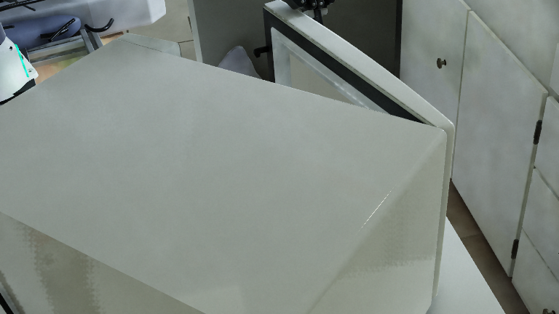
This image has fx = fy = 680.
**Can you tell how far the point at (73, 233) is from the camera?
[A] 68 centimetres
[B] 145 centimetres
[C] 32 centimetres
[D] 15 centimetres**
A

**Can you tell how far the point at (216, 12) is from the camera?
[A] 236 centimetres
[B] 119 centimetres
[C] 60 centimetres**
A

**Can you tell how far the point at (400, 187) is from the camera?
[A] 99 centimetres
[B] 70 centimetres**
B

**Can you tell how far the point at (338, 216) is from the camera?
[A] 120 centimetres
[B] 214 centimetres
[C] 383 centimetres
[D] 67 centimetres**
D

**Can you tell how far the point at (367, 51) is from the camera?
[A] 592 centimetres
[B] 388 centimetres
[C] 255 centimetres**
C

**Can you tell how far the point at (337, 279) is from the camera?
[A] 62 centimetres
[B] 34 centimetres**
A

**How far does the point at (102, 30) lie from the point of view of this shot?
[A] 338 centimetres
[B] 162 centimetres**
B

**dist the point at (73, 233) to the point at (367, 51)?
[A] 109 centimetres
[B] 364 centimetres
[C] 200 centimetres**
C

